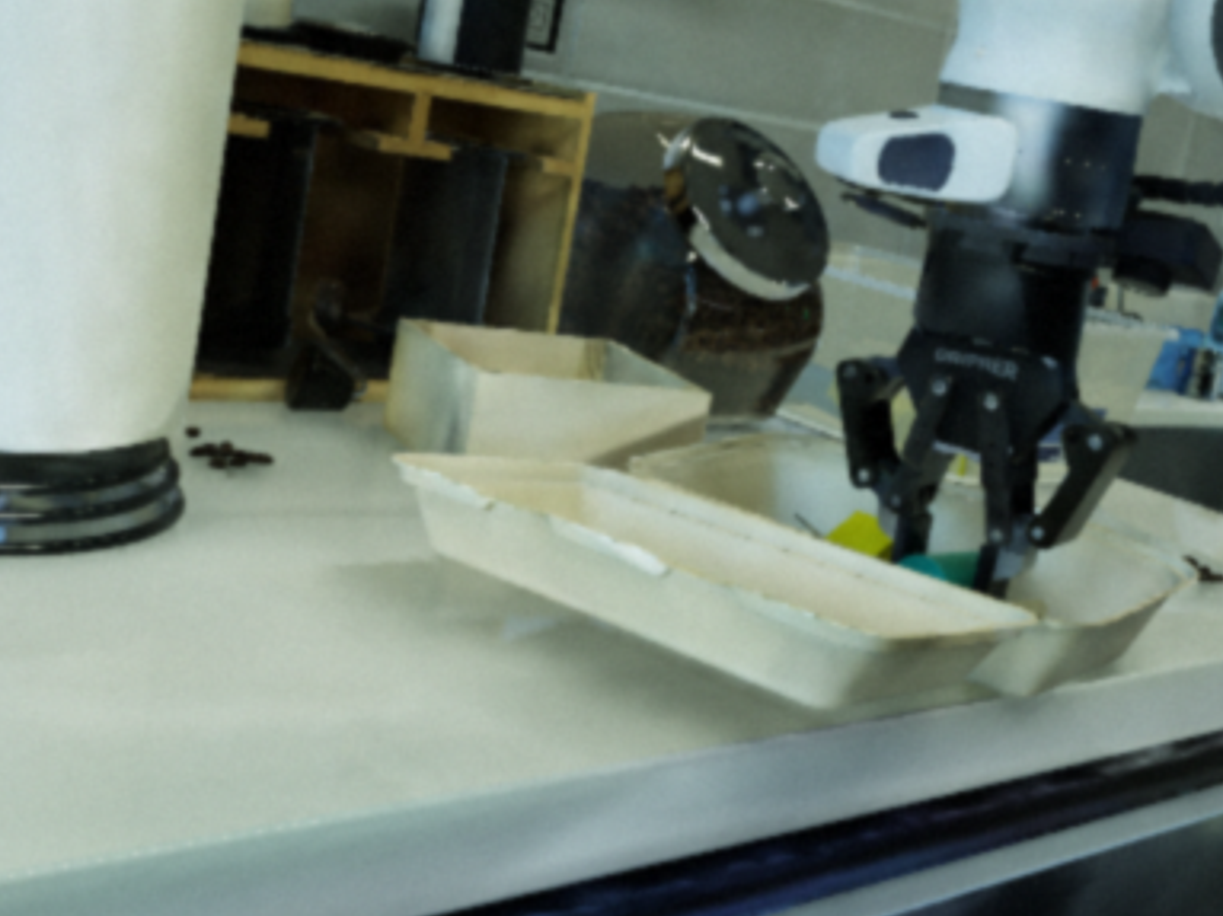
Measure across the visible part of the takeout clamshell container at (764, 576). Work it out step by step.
Physical span ≈ 28.5 cm
Opposite edges: (451, 456), (1106, 663)
Apparent span = √((1106 - 451)² + (663 - 456)²) = 687 px
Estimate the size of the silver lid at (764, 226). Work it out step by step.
Physical span ≈ 12.7 cm
Opposite edges: (675, 137), (817, 279)
Apparent span = √((817 - 675)² + (279 - 137)²) = 201 px
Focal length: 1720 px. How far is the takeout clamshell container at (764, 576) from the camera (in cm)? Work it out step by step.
Distance from the camera = focal length · physical span / apparent span = 1720 · 28.5 / 687 = 71.4 cm
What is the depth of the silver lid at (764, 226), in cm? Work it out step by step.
Distance from the camera = focal length · physical span / apparent span = 1720 · 12.7 / 201 = 108.7 cm
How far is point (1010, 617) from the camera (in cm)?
65.2
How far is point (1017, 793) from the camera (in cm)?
73.4
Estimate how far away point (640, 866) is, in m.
0.569
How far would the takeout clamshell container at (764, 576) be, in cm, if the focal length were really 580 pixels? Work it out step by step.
Distance from the camera = focal length · physical span / apparent span = 580 · 28.5 / 687 = 24.1 cm
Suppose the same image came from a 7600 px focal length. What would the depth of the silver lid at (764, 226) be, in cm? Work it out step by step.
Distance from the camera = focal length · physical span / apparent span = 7600 · 12.7 / 201 = 480.2 cm
